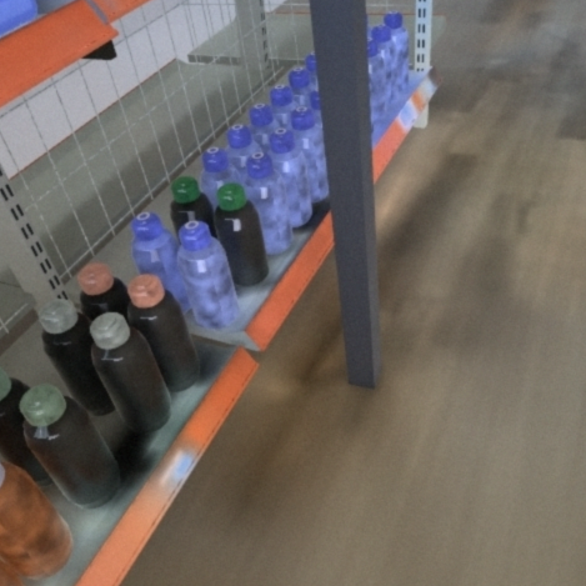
As far as I can tell, the spot at pixel (392, 53) is 123.8 centimeters from the camera.
The photo places the bottle near (199, 279) at a depth of 79.0 centimeters.
The z-distance from the camera to the spot at pixel (346, 314) is 83.4 centimeters.
The spot at pixel (253, 261) sits 88.4 centimeters from the camera.
The z-distance from the camera to the spot at pixel (16, 562) is 59.0 centimeters.
